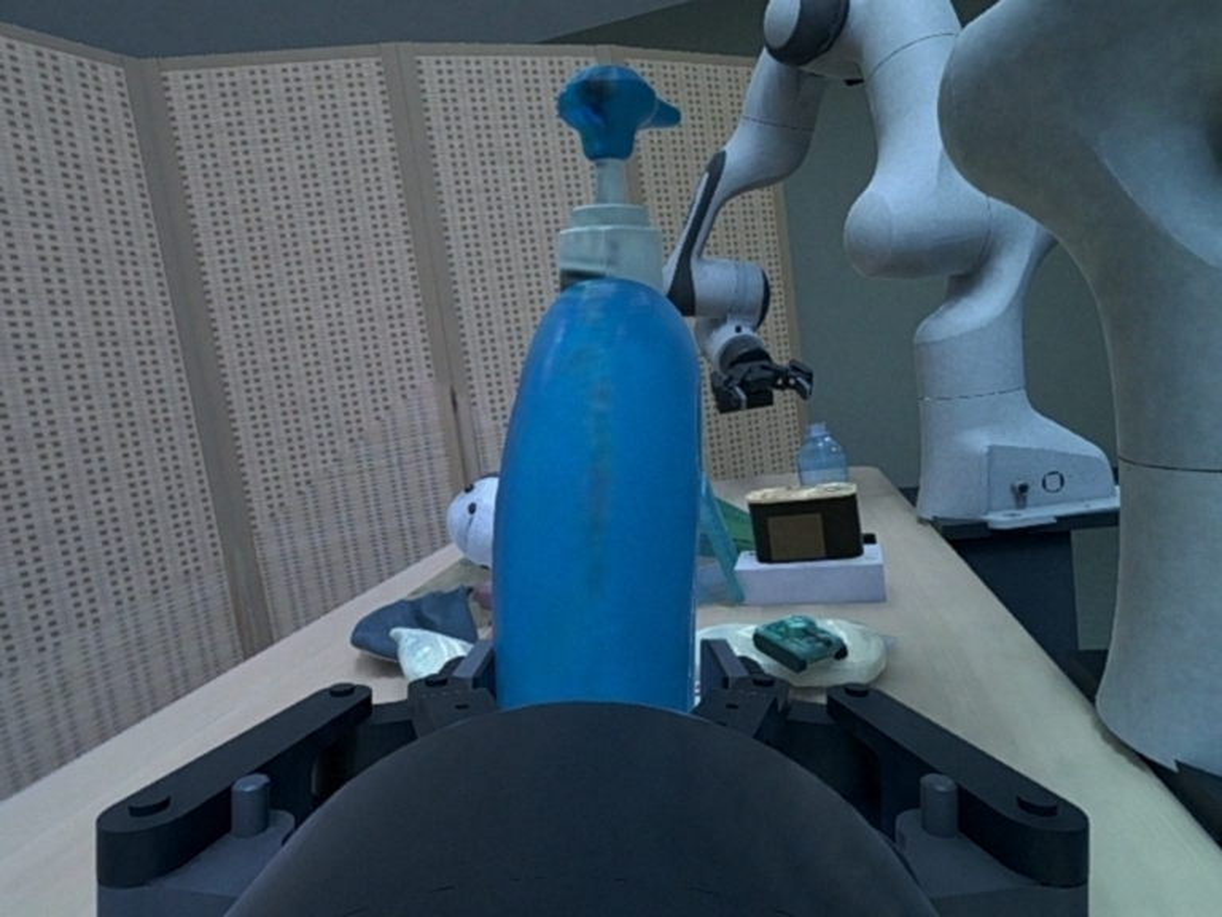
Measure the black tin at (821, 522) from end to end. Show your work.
True size: about 9.6 cm
Edges: (751, 529), (860, 519)
Size in pixels = sqrt((860 - 751)^2 + (529 - 519)^2) = 109 px
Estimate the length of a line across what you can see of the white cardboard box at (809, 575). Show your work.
True size: about 12.7 cm
Edges: (736, 577), (884, 573)
Size in pixels = sqrt((884 - 736)^2 + (577 - 573)^2) = 148 px
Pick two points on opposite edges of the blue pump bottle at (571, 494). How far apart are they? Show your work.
True size: about 5.1 cm
Edges: (496, 492), (701, 498)
Size in pixels = sqrt((701 - 496)^2 + (498 - 492)^2) = 205 px
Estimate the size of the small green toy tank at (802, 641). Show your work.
True size: about 4.9 cm
Edges: (763, 654), (830, 632)
Size in pixels = sqrt((830 - 763)^2 + (654 - 632)^2) = 71 px
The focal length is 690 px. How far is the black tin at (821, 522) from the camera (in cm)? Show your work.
Depth = focal length * true size / size in pixels = 690 * 9.6 / 109 = 60.8 cm
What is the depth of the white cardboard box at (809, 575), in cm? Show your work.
Depth = focal length * true size / size in pixels = 690 * 12.7 / 148 = 59.2 cm
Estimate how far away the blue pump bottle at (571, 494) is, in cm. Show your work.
Depth = focal length * true size / size in pixels = 690 * 5.1 / 205 = 17.2 cm
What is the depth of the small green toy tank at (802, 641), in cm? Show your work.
Depth = focal length * true size / size in pixels = 690 * 4.9 / 71 = 47.6 cm
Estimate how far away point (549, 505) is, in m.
0.160
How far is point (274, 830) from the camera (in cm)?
10.4
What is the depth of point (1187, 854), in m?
0.282
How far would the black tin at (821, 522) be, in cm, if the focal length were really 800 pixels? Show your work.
Depth = focal length * true size / size in pixels = 800 * 9.6 / 109 = 70.5 cm
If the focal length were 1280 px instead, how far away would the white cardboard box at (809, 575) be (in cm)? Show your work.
Depth = focal length * true size / size in pixels = 1280 * 12.7 / 148 = 109.8 cm
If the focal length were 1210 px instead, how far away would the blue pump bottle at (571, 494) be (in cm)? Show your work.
Depth = focal length * true size / size in pixels = 1210 * 5.1 / 205 = 30.1 cm
